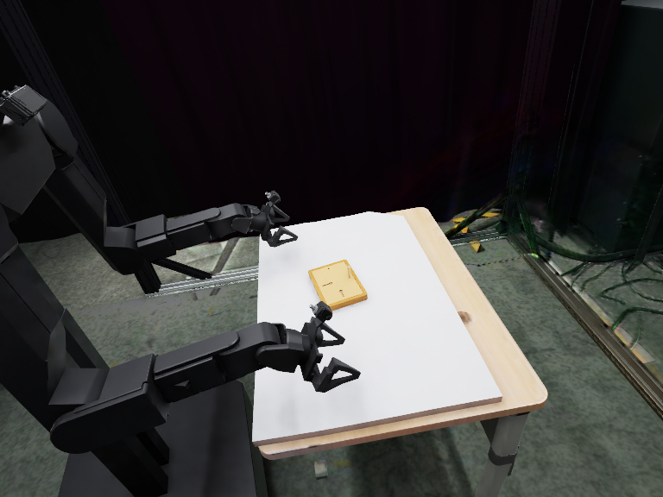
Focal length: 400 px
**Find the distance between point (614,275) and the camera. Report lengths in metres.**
About 2.02 meters.

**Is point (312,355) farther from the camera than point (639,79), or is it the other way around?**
That would be point (639,79).

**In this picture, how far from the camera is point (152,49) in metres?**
Looks like 2.00 meters.

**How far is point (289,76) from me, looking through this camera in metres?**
That's 2.11 meters.

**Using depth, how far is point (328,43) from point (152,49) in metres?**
About 0.89 meters, straight-line.

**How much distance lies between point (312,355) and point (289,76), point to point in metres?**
The distance is about 1.79 meters.

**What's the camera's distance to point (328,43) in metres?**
The camera is 2.02 meters from point (328,43).

